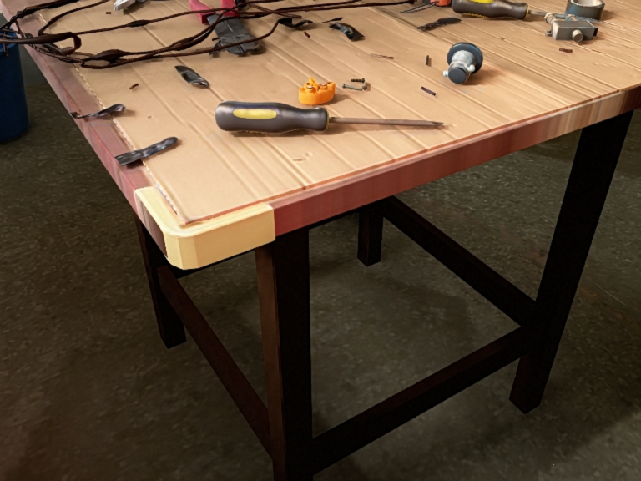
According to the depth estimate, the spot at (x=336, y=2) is 80.4cm from the camera.
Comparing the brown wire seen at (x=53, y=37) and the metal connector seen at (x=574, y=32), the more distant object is the metal connector.
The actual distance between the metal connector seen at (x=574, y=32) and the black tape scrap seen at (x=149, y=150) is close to 47.0cm.
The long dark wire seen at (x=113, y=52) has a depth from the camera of 63.2cm.
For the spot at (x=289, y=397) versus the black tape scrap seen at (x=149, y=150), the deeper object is the spot at (x=289, y=397).
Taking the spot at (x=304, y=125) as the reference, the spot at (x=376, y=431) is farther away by 37.2cm.
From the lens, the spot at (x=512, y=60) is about 64.4cm away.
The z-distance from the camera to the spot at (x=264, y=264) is 60.5cm.
